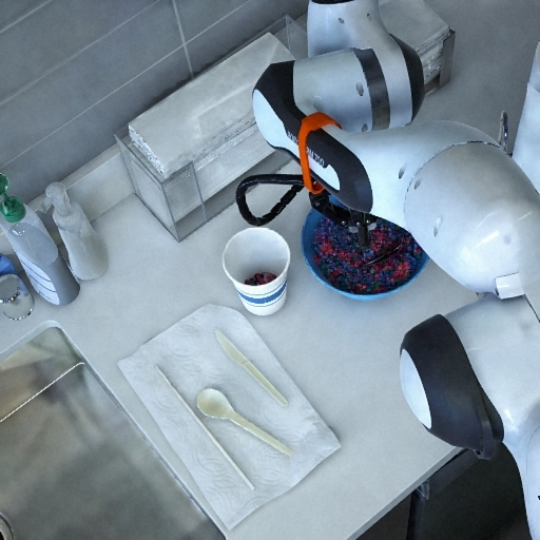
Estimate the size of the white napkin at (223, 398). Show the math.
Physical size ≈ 27.9 cm
Edges: (174, 324), (286, 490)
Size in pixels = √((286 − 174)² + (490 − 324)²) = 200 px
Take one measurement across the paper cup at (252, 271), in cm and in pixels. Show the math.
Physical size ≈ 7.9 cm
Edges: (224, 271), (286, 271)
Size in pixels = 286 − 224 = 62 px
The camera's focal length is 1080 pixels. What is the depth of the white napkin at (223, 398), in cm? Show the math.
Depth = focal length × physical size / size in pixels = 1080 × 27.9 / 200 = 150.7 cm
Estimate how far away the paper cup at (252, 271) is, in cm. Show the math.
Depth = focal length × physical size / size in pixels = 1080 × 7.9 / 62 = 137.6 cm
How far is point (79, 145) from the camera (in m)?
1.454
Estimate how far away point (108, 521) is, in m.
1.536
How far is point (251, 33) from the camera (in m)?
1.531
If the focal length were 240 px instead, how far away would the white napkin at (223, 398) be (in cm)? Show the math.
Depth = focal length × physical size / size in pixels = 240 × 27.9 / 200 = 33.5 cm
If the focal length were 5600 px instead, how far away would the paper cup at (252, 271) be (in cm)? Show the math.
Depth = focal length × physical size / size in pixels = 5600 × 7.9 / 62 = 713.5 cm
